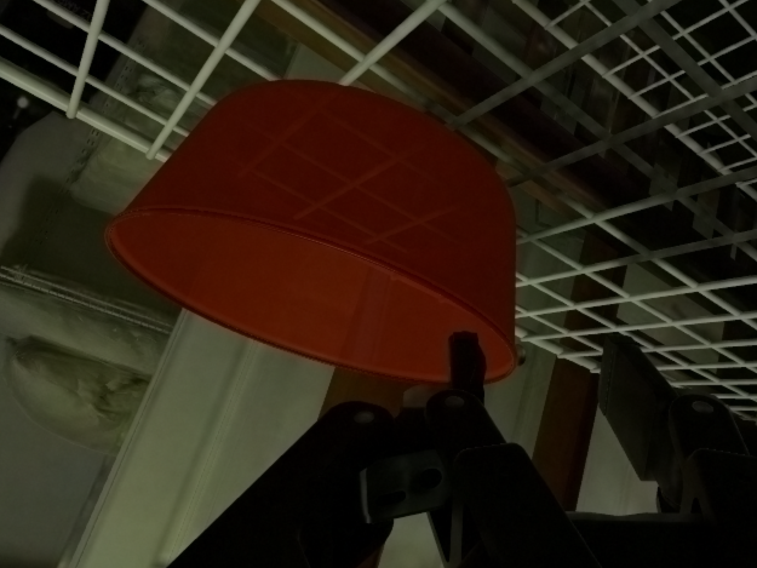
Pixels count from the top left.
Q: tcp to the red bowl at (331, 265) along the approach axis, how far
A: Around 7.1 cm
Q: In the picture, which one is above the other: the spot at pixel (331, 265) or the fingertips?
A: The spot at pixel (331, 265)
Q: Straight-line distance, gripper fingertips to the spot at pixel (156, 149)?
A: Around 14.6 cm
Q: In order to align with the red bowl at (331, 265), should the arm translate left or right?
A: Left
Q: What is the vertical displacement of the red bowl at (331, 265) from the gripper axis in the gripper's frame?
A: Up: 0.7 cm
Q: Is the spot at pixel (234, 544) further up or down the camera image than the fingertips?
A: Down
